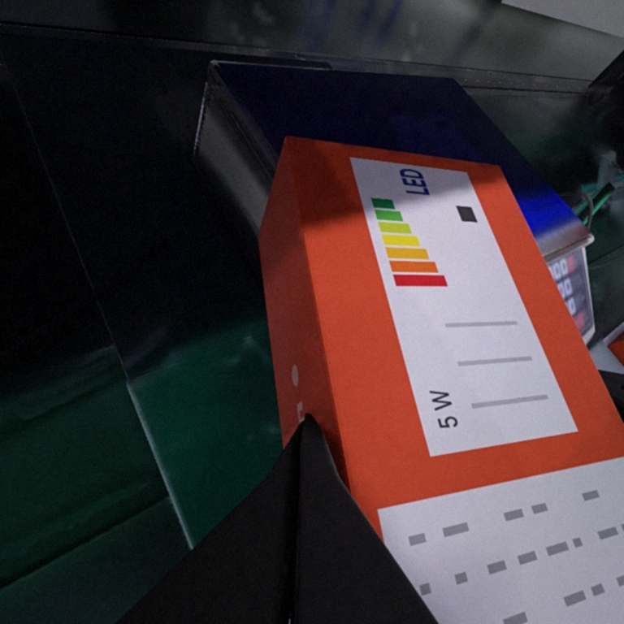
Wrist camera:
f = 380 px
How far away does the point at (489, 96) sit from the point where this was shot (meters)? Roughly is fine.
0.84 m.

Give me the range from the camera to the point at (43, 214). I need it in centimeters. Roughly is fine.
32 cm.

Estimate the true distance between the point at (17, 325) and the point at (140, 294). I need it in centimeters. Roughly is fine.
9 cm.

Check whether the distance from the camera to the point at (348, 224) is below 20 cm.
Yes.

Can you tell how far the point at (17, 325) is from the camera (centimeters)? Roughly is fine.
27 cm.

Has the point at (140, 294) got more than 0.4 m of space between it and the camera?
No.

